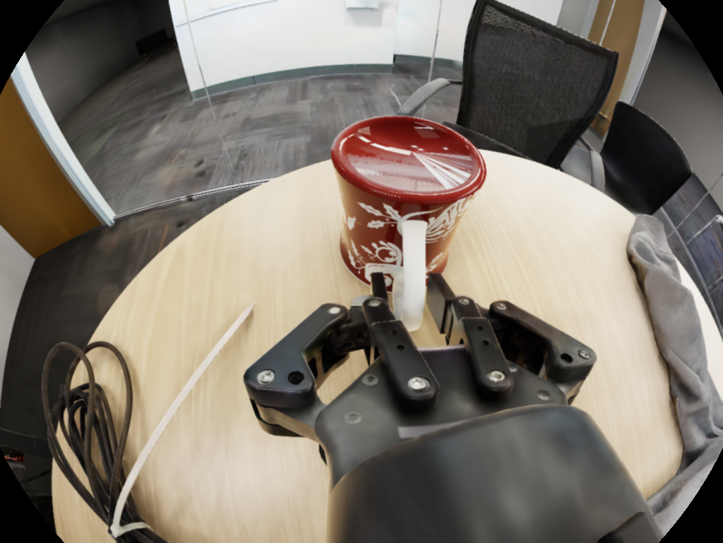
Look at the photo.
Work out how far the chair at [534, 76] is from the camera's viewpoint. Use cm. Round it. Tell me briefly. The distance from the camera to the chair at [534, 76] is 58 cm.
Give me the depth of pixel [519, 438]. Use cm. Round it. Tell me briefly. Relative to the camera, pixel [519, 438] sits at a depth of 3 cm.
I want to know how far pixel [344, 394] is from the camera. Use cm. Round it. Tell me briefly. Pixel [344, 394] appears at a camera distance of 8 cm.
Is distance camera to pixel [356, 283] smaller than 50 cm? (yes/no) yes
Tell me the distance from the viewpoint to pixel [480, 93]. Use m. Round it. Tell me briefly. Seen from the camera, pixel [480, 93] lies at a depth of 0.72 m.
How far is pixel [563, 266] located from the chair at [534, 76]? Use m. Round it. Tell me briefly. The straight-line distance between pixel [563, 266] and the chair at [534, 76] is 0.76 m.
